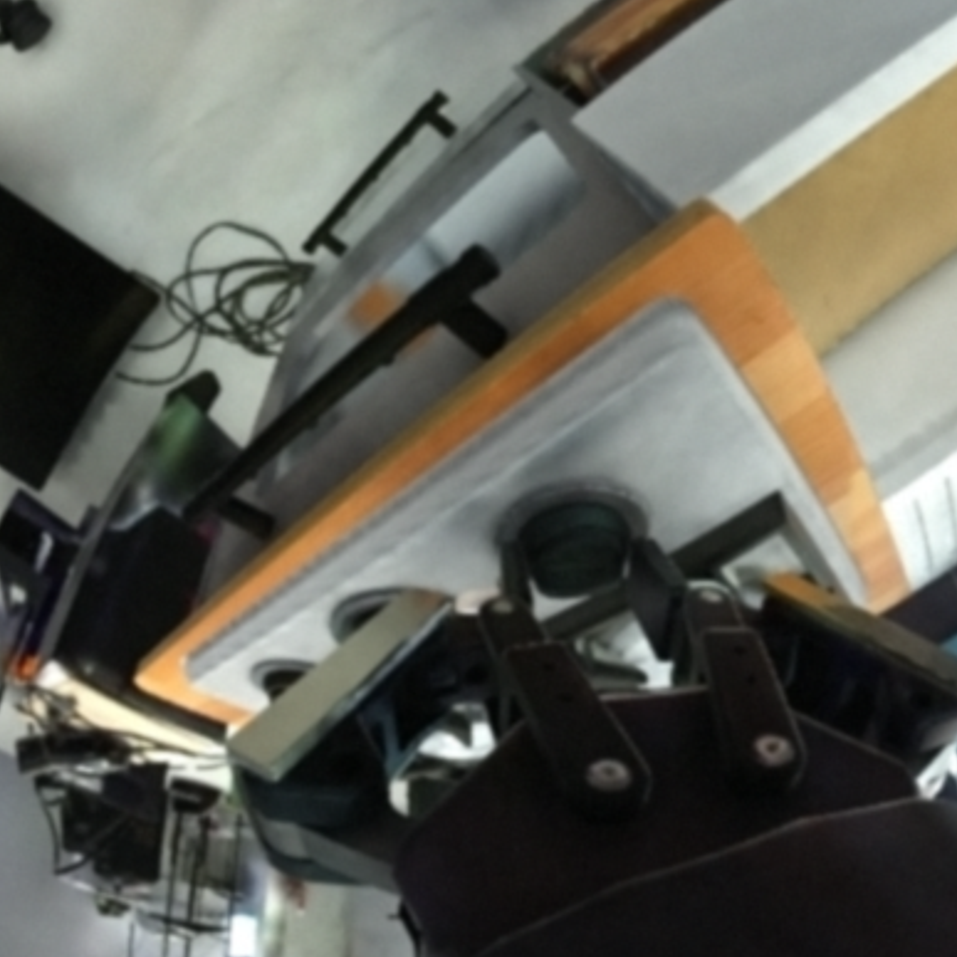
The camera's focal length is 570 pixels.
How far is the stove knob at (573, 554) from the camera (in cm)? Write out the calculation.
Actual size ≈ 2.8 cm
Opposite edges: (573, 502), (573, 597)
Size in pixels = 597 − 502 = 95 px
Depth = focal length × actual size ÷ size in pixels = 570 × 2.8 ÷ 95 = 16.8 cm
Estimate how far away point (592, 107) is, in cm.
22.8
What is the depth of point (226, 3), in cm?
46.6
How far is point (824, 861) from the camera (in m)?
0.030
